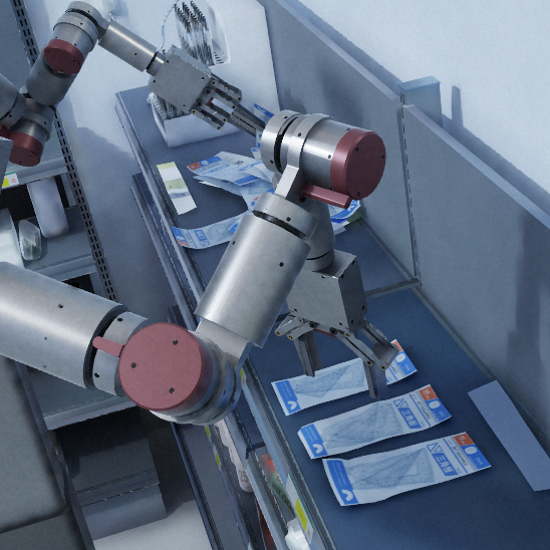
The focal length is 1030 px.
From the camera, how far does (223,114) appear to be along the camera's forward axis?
1878mm

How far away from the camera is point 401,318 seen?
1.52m

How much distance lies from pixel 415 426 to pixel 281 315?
34.6 cm

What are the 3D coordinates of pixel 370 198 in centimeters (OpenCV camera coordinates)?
(16.1, -12.9, 173.6)

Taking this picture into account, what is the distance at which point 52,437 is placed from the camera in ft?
8.79

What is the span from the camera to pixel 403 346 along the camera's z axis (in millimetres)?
1457

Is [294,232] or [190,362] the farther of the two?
[294,232]

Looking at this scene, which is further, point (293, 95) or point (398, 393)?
point (293, 95)

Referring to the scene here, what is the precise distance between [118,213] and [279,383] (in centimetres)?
144.0

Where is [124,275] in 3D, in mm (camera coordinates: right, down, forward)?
(-409, 2, 2844)

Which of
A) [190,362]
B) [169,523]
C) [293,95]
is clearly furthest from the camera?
[169,523]

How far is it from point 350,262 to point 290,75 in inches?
41.40

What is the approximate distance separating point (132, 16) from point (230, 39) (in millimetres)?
491

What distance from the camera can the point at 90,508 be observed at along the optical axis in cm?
266.8

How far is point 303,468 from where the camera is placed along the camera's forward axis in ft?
4.13

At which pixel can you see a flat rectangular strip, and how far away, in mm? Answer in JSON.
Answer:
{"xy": [529, 456], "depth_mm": 1209}

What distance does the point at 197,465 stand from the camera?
2643mm

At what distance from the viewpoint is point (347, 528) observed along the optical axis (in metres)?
1.16
